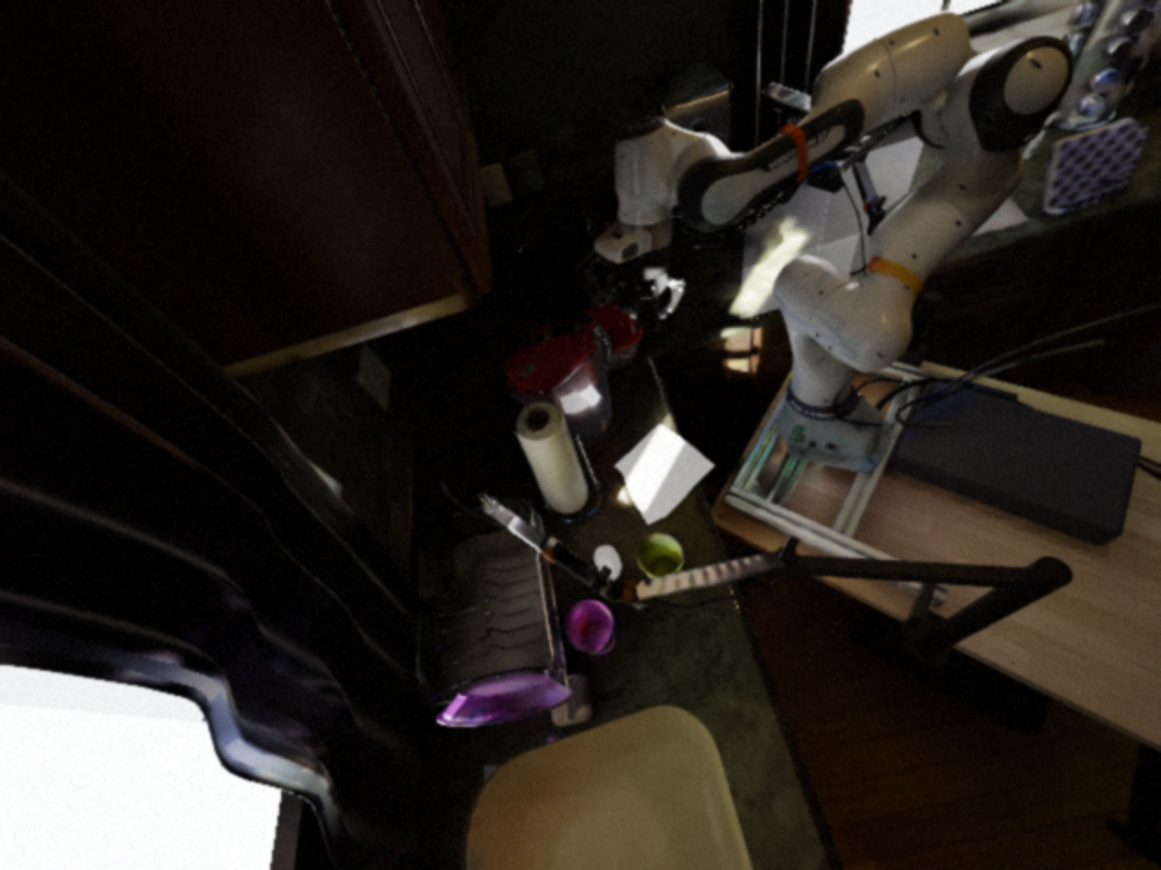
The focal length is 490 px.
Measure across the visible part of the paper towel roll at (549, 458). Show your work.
True span ≈ 8.6 cm
Edge pixels: (529, 465), (574, 450)
Apparent span = √((574 - 529)² + (465 - 450)²) = 47 px
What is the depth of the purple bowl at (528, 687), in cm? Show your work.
True span ≈ 17.6 cm
Edge pixels: (439, 712), (566, 687)
Apparent span = √((566 - 439)² + (712 - 687)²) = 129 px
Distance from the camera = focal length × true span / apparent span = 490 × 17.6 / 129 = 66.9 cm
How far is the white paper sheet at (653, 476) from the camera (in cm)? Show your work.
True span ≈ 17.0 cm
Edge pixels: (632, 498), (687, 443)
Apparent span = √((687 - 632)² + (498 - 443)²) = 78 px
Distance from the camera = focal length × true span / apparent span = 490 × 17.0 / 78 = 106.8 cm
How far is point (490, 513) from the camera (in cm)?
70.0
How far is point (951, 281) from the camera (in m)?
1.267
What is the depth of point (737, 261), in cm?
133.6
